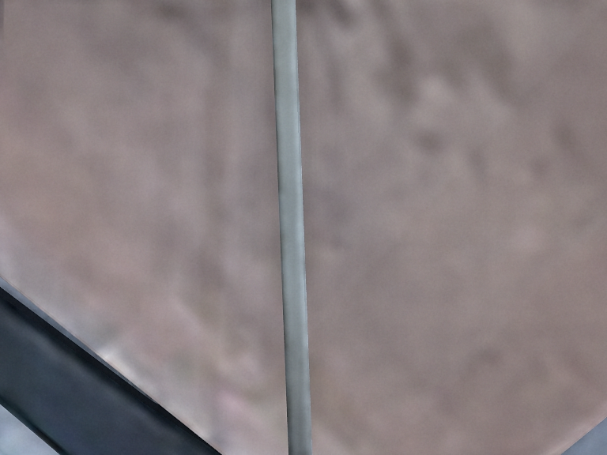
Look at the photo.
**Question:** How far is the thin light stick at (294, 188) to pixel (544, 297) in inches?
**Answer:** 2.5 inches

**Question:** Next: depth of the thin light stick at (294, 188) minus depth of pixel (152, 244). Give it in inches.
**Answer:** -1.5 inches

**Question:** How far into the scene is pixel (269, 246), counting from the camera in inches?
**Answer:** 5.7 inches

